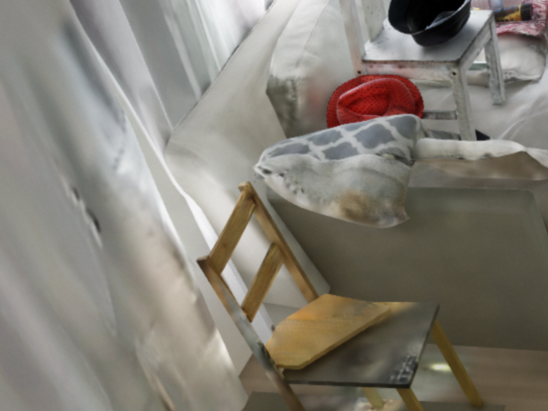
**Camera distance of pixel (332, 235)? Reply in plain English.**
In this image, the depth of pixel (332, 235) is roughly 3.55 metres.

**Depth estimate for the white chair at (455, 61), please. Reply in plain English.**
The camera is separated from the white chair at (455, 61) by 3.41 metres.

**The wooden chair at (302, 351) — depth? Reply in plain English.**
Looking through the camera, the wooden chair at (302, 351) is about 3.36 metres away.

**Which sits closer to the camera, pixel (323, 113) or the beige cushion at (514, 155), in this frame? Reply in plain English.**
Comparing how far pixel (323, 113) and the beige cushion at (514, 155) are from the camera, the nearer is the beige cushion at (514, 155).

